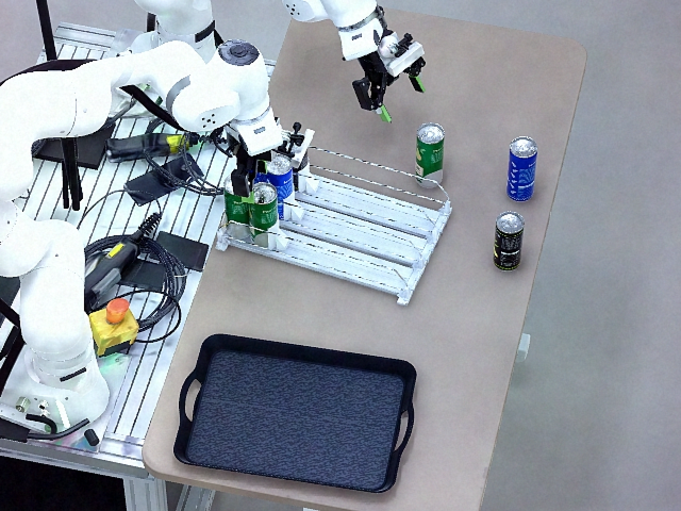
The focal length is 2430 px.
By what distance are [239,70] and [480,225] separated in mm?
680

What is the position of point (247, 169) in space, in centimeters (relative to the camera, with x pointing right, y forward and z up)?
(-16.6, 433.6, 15.3)

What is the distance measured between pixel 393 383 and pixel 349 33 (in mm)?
660

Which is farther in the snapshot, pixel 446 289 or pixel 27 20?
pixel 27 20

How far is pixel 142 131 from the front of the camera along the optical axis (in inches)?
194.22

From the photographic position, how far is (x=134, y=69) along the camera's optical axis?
13.694ft

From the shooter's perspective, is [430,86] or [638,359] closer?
[430,86]

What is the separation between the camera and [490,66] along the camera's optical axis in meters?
4.853

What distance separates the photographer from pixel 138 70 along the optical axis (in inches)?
164.65

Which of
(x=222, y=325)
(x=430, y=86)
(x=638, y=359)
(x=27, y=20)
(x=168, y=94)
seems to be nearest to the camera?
(x=168, y=94)

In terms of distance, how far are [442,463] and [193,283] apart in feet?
2.316

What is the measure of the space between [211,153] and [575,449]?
1.110 meters

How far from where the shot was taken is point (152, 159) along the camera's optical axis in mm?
4886

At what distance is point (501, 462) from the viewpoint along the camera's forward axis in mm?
5350

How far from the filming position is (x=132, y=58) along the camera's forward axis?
164.02 inches

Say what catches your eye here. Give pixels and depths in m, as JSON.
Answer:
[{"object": "black can", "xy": [512, 220], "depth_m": 4.450}, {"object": "blue can", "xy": [527, 164], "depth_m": 4.539}, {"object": "green can", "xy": [430, 152], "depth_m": 4.566}, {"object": "black serving tray", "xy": [275, 405], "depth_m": 4.324}]

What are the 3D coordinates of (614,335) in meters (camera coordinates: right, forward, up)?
(0.627, 5.570, -0.184)

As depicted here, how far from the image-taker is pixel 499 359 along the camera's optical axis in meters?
4.392
